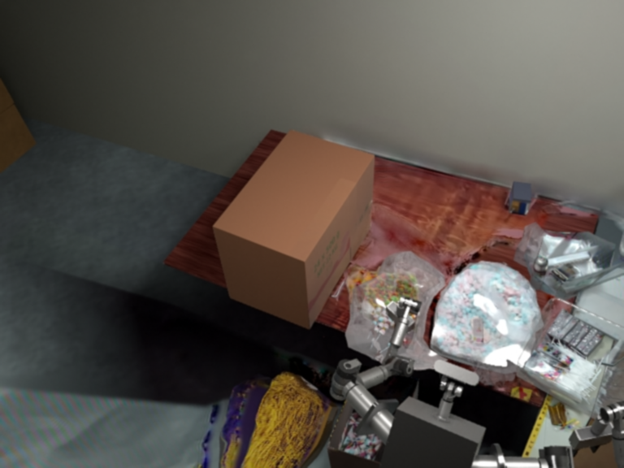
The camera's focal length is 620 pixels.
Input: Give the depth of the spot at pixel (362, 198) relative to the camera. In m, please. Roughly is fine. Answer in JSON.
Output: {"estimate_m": 3.1}
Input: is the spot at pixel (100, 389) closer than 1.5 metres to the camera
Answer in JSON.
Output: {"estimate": false}
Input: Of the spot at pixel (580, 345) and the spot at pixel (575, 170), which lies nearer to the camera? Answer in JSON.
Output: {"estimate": "spot at pixel (580, 345)"}
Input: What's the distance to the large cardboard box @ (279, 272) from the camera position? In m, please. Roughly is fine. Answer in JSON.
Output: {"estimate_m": 2.8}
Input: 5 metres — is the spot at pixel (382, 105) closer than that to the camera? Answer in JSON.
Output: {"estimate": true}
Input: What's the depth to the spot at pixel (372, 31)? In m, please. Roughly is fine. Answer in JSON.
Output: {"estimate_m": 3.2}
